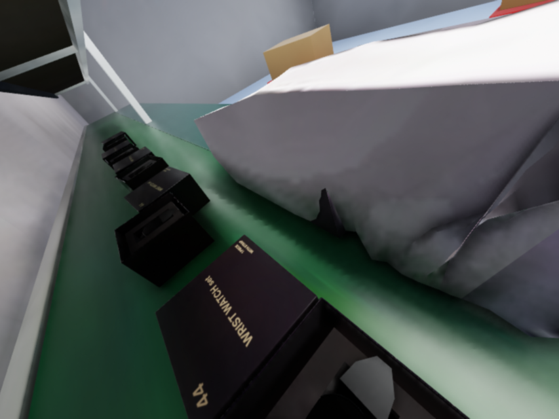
Q1. Is the open box at pixel (170,256) nearer to the point the photo was taken from than the black lid at pixel (223,323)?
A1. no

Q2. Depth of the surface at (29,337) from the viewer? Measure in inches. Tell me briefly.
A2. Roughly 11.9 in from the viewpoint.

Q3. Could you estimate how far the surface at (245,399) is from the camera? Measure in inches. Tell me briefly.
A3. Close to 4.8 in.

Q4. Estimate how far from the lens the surface at (263,416) is. Measure in inches. Answer in a sentence.
A4. It's about 5.7 in away.

Q5. Please determine whether the surface at (208,276) is closer to the camera than the surface at (474,207).
A5. no

Q6. If I drew a straight line from the black lid at pixel (223,323) to the open box at pixel (170,256), how long would it be? Measure in inches. Answer in a sentence.
A6. It comes to 6.8 in.

Q7. Tell me the distance between the camera and the surface at (301,229). Measure in inches. Answer in a sentence.
A7. It's roughly 11.0 in from the lens.

